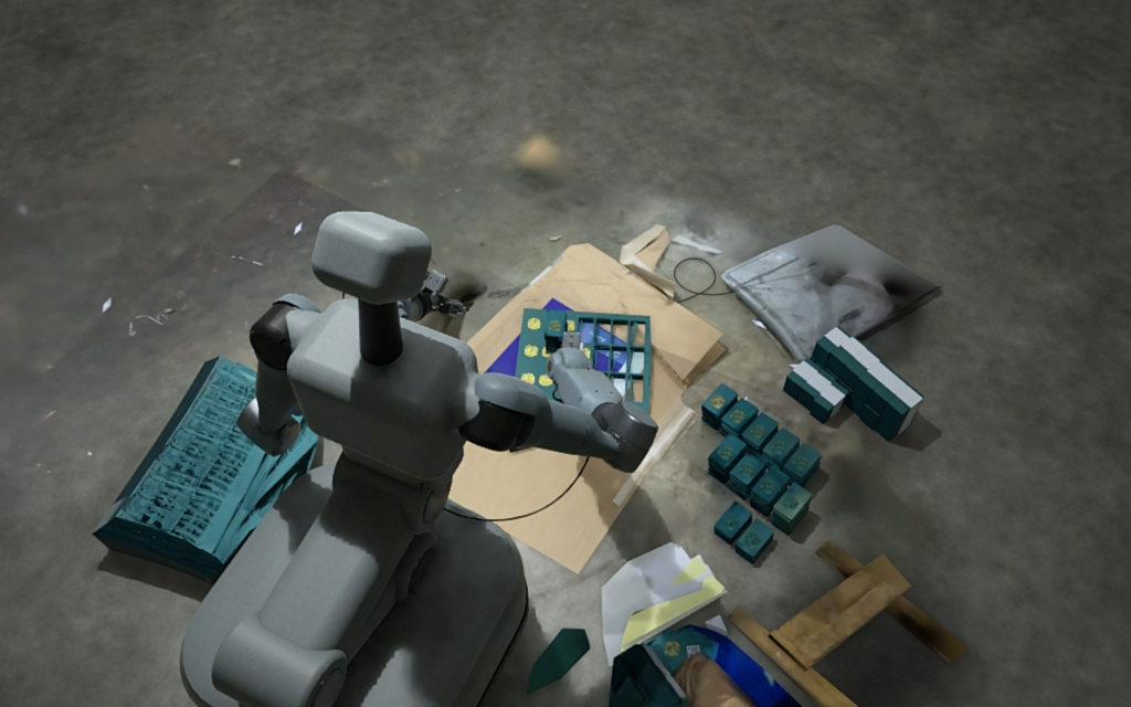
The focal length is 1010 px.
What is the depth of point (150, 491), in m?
2.312
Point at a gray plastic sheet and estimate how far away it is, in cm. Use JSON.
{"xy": [864, 298], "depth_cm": 278.2}
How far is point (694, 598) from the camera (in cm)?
229.0
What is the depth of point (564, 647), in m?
2.225
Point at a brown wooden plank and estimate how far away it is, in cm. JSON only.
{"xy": [870, 595], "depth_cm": 226.2}
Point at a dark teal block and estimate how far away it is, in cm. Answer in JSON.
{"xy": [834, 397], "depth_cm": 254.9}
